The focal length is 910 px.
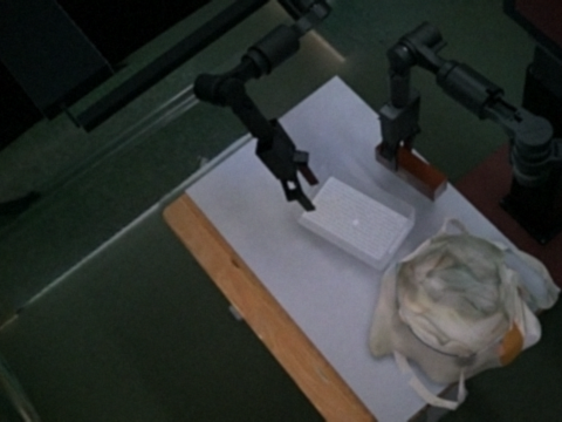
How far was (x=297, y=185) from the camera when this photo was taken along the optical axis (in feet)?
6.567

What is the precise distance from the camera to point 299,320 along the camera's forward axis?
2099mm

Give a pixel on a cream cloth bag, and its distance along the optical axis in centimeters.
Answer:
(485, 322), 199.6 centimeters

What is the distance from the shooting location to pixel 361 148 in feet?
7.424

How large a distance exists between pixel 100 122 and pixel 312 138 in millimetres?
1147

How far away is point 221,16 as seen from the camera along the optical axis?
1220 millimetres

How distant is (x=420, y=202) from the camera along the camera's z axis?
2.173 m

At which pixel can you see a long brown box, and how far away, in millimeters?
(429, 175), 2069 millimeters

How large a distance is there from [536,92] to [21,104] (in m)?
1.818

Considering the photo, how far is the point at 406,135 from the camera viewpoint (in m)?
2.034

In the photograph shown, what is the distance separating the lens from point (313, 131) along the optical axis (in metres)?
2.306

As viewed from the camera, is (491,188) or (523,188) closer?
(523,188)

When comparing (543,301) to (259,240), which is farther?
(259,240)

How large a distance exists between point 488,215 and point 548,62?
0.832 m

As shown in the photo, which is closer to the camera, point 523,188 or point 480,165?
point 523,188

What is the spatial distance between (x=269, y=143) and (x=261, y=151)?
2.5 cm

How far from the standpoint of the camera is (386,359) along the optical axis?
2.025 meters

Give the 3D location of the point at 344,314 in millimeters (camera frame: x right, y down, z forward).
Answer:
(147, 238, 2086)

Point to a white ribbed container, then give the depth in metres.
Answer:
[342,212], 2.191 metres

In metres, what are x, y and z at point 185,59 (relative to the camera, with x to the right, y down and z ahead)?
(-0.128, -0.203, 1.215)
